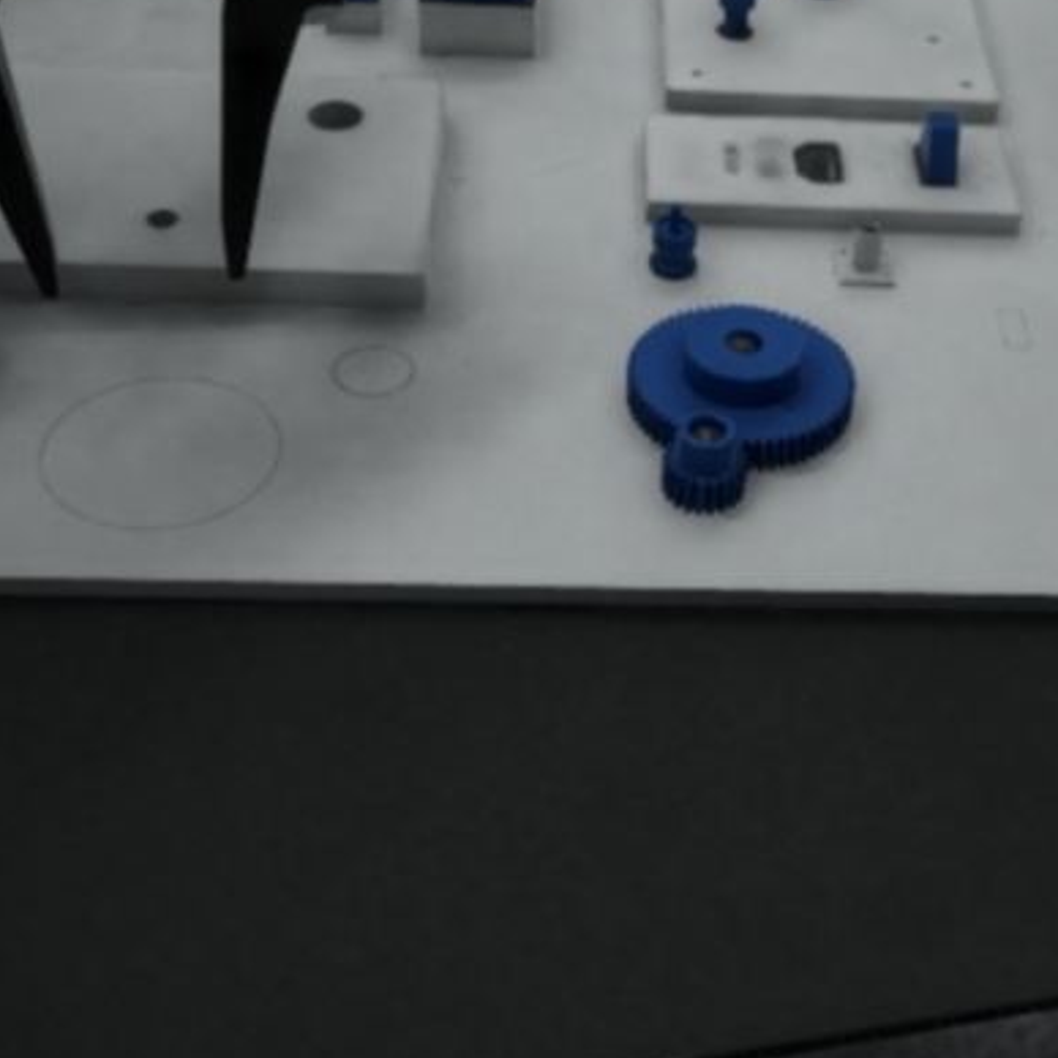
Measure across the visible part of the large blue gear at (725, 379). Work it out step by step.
Physical span ≈ 6.3 cm
Endpoints: (630, 352), (850, 414)
Apparent span = sqrt((850 - 630)^2 + (414 - 352)^2) = 229 px
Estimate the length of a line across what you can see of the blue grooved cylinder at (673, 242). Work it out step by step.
Physical span ≈ 2.3 cm
Endpoints: (673, 204), (673, 280)
Apparent span = 280 - 204 = 76 px
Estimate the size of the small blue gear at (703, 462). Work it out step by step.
Physical span ≈ 2.5 cm
Endpoints: (703, 411), (703, 509)
Apparent span = 509 - 411 = 98 px
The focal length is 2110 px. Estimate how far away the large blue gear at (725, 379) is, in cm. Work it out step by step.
Distance from the camera = focal length * physical span / apparent span = 2110 * 6.3 / 229 = 58.0 cm
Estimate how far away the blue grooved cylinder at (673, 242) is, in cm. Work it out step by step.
Distance from the camera = focal length * physical span / apparent span = 2110 * 2.3 / 76 = 63.9 cm
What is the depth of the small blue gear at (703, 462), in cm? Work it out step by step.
Distance from the camera = focal length * physical span / apparent span = 2110 * 2.5 / 98 = 53.8 cm
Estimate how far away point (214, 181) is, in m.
0.620
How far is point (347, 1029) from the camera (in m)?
0.435
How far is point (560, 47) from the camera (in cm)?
72.0
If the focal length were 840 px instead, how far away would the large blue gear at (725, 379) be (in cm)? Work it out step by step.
Distance from the camera = focal length * physical span / apparent span = 840 * 6.3 / 229 = 23.1 cm
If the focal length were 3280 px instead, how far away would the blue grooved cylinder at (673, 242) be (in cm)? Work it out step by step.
Distance from the camera = focal length * physical span / apparent span = 3280 * 2.3 / 76 = 99.3 cm
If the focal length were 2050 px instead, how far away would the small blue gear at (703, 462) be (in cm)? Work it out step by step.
Distance from the camera = focal length * physical span / apparent span = 2050 * 2.5 / 98 = 52.3 cm
